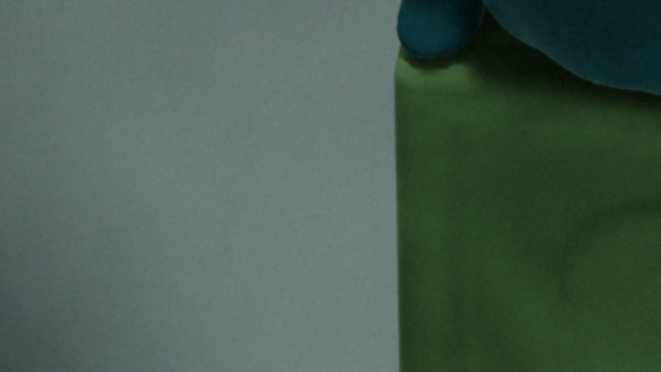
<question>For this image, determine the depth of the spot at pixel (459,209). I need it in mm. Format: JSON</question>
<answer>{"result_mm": 405}</answer>
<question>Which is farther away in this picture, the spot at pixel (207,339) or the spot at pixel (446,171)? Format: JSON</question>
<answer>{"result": "spot at pixel (207,339)"}</answer>
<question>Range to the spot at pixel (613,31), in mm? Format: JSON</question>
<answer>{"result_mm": 375}</answer>
